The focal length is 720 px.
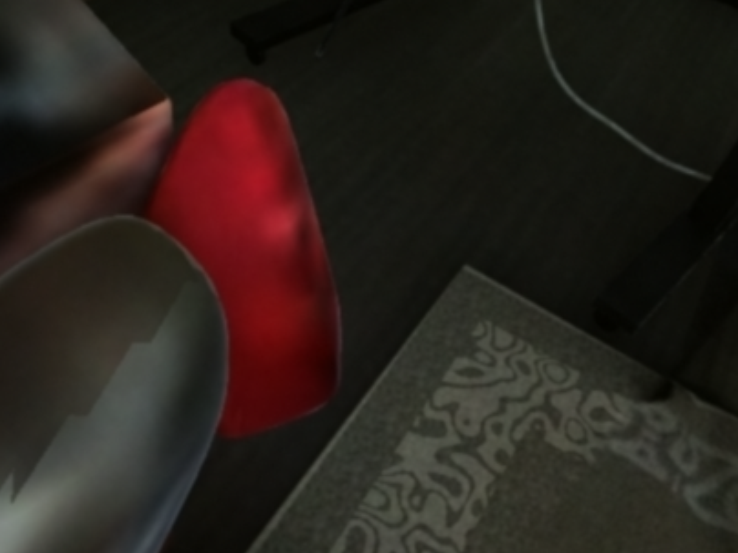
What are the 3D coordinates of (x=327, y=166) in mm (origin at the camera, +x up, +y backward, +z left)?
(184, -1222, 68)

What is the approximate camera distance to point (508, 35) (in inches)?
61.50

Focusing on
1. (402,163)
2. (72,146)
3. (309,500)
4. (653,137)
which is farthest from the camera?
(653,137)

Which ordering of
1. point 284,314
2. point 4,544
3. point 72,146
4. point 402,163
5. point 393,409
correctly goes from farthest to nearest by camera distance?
point 402,163, point 393,409, point 284,314, point 72,146, point 4,544

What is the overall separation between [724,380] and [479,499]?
17.62 inches

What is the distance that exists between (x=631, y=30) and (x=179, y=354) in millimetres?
1644

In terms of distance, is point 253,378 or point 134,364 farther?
point 253,378

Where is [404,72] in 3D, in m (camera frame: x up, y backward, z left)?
(0.402, -1.424, -0.072)

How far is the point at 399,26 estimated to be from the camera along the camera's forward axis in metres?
1.52

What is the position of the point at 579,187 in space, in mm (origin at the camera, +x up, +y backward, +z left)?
(161, -1275, -380)

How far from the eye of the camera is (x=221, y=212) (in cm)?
37.3

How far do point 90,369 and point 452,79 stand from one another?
4.177 ft

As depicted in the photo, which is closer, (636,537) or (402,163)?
(636,537)

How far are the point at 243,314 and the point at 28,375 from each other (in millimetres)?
166

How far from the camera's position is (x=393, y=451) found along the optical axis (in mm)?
895

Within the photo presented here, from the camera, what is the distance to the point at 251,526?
32.45 inches

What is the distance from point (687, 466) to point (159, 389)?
851mm

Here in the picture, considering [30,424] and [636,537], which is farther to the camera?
[636,537]

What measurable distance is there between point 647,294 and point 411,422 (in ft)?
1.28

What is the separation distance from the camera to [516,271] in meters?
1.13

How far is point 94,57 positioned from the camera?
33.0cm

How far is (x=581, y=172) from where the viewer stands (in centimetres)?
130.1

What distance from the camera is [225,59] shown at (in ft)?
4.50
